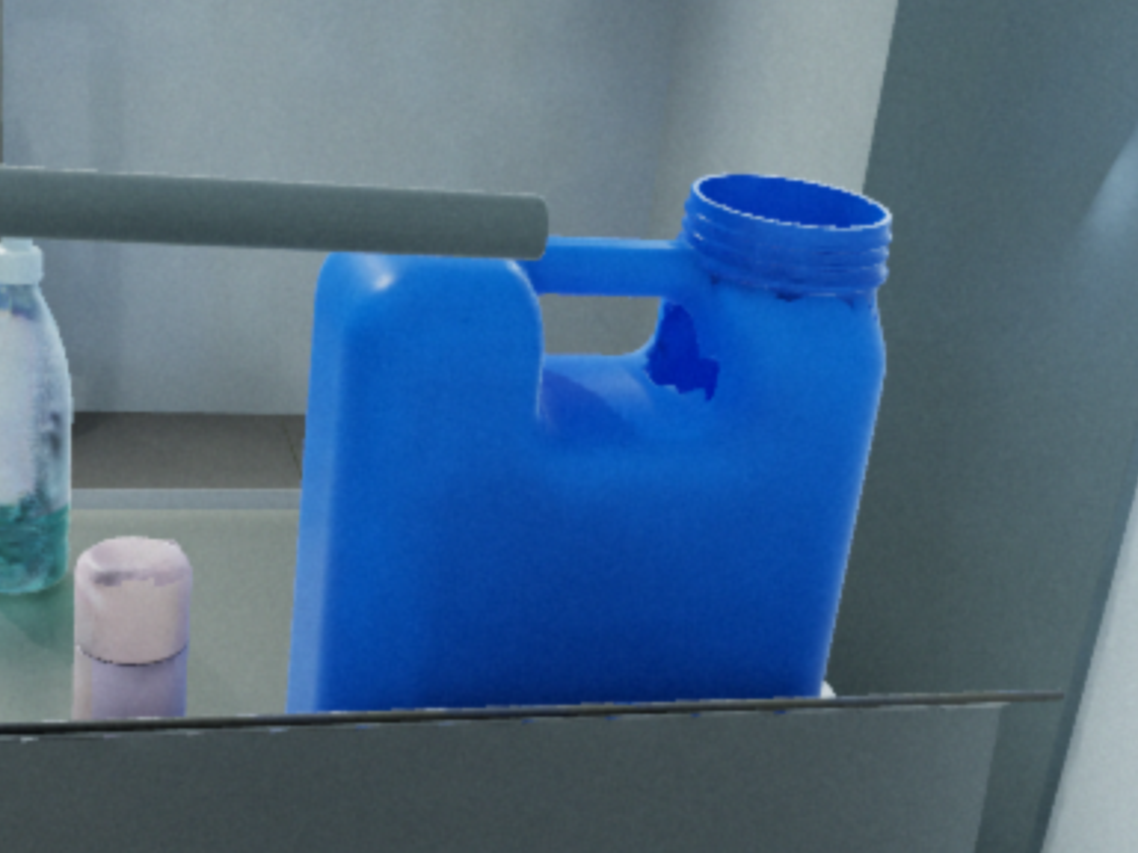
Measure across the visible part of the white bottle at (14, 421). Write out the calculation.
True size ≈ 22.6 cm
Opposite edges: (14, 284), (14, 591)
Size in the image = 591 - 284 = 307 px
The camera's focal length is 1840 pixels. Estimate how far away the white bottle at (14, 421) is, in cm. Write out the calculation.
Distance = focal length · true size / size in the image = 1840 · 22.6 / 307 = 135.5 cm
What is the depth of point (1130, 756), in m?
2.386
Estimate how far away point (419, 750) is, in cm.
102.6
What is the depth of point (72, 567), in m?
1.394
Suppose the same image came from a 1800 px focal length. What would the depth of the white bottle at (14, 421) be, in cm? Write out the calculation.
Distance = focal length · true size / size in the image = 1800 · 22.6 / 307 = 132.5 cm
